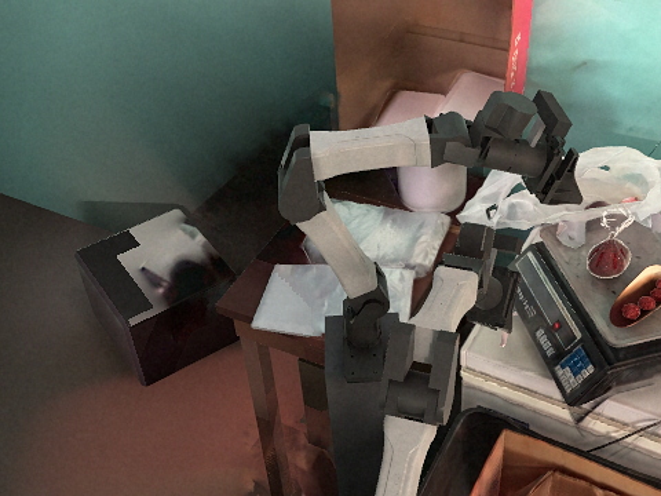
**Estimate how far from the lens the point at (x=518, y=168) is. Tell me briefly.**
It's 1.45 m away.

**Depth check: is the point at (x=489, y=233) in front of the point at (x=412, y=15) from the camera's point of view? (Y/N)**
Y.

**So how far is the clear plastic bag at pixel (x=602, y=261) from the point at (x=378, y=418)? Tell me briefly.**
My estimate is 0.51 m.

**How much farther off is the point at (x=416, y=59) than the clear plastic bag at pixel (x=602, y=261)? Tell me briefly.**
Estimated 0.66 m.

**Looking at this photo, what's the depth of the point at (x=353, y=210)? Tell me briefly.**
Around 2.28 m.

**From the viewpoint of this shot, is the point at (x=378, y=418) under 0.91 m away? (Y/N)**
N.

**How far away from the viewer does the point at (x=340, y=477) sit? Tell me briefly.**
Its depth is about 1.88 m.

